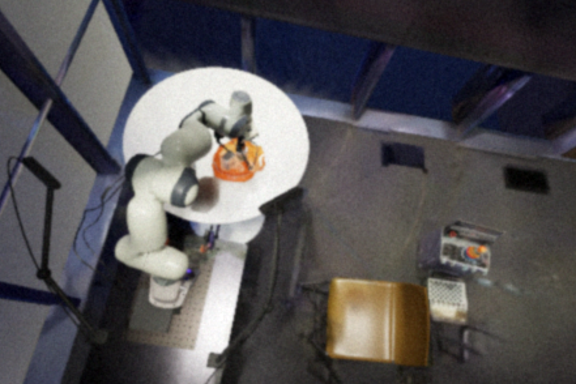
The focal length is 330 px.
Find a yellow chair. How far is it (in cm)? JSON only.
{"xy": [379, 323], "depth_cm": 180.9}
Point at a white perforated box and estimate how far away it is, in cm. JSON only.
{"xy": [442, 289], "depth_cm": 263.6}
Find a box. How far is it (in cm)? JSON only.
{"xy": [443, 252], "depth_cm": 238.8}
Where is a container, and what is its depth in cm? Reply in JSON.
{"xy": [434, 306], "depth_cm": 260.8}
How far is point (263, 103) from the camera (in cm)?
177.9
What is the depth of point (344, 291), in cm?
182.3
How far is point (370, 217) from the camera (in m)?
2.795
